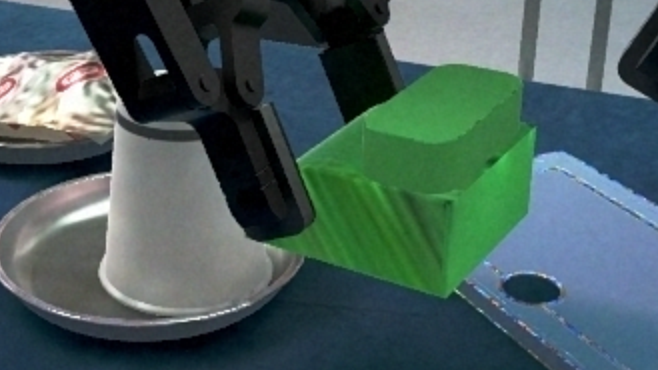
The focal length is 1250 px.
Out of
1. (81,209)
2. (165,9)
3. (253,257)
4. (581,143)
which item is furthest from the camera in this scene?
(581,143)

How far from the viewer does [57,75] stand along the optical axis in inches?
24.67

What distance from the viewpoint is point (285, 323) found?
20.29 inches

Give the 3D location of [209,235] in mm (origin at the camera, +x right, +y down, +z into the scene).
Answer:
(-48, 20, 501)

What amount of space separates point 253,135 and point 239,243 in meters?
0.171

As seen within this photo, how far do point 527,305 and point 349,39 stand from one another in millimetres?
164

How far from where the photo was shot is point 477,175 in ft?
1.144

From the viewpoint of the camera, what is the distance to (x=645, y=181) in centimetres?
64.5

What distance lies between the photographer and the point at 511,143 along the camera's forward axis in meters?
0.369

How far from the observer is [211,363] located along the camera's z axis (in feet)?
1.600

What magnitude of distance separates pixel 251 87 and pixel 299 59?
0.450 m

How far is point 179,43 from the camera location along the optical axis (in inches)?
12.57

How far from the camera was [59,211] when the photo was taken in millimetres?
574

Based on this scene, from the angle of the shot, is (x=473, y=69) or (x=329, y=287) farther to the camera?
(x=329, y=287)

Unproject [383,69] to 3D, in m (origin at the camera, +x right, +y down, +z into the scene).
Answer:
(0.017, -0.037, 0.400)

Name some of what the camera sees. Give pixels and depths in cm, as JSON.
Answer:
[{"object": "green toy block", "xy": [461, 189], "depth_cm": 34.1}]

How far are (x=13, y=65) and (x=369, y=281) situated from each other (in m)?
0.229
